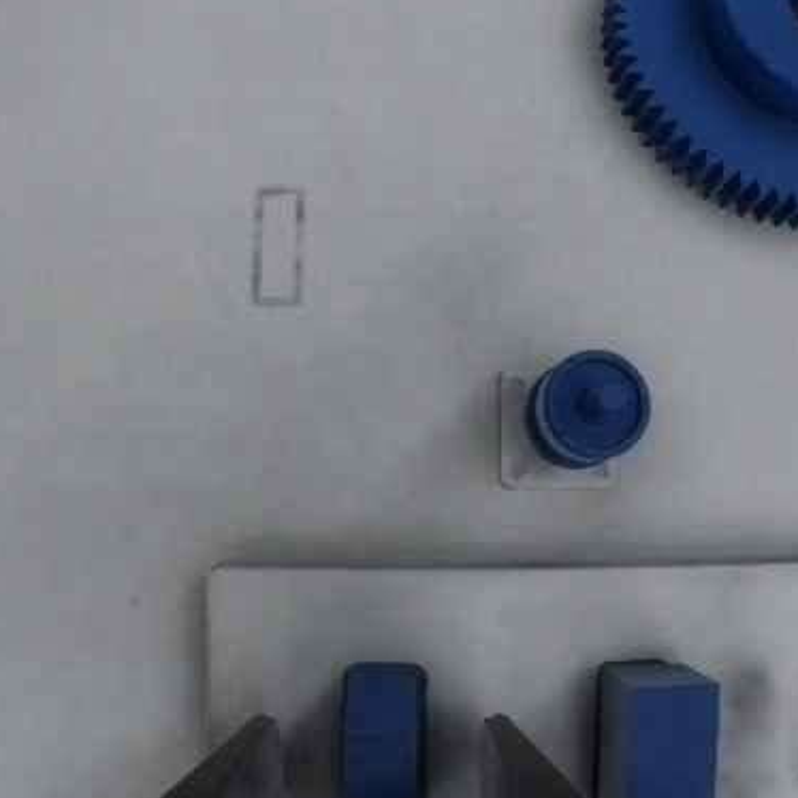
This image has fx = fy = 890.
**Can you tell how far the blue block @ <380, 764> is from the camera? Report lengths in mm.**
Around 102 mm

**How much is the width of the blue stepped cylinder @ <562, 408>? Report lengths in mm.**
Around 13 mm

